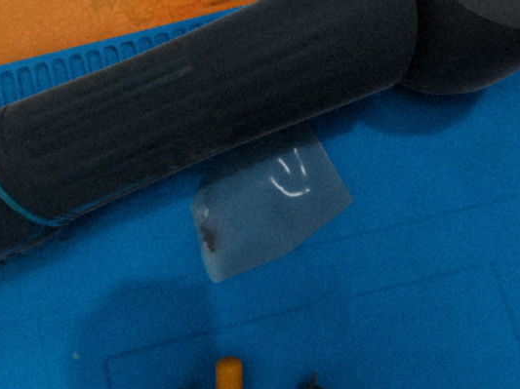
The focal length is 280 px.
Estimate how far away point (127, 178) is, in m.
0.069
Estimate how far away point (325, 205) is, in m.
0.091
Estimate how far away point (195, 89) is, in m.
0.062
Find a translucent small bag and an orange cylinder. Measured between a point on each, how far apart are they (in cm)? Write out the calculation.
Translucent small bag: pixel (277, 197), depth ≈ 8.9 cm
Orange cylinder: pixel (223, 365), depth ≈ 8.3 cm
Offset in the image plane ≈ 5.3 cm
Depth offset = 8.9 - 8.3 = 0.6 cm
Total distance = √(offset in the image plane² + depth offset²) = √(5.3² + 0.6²) = 5.3 cm
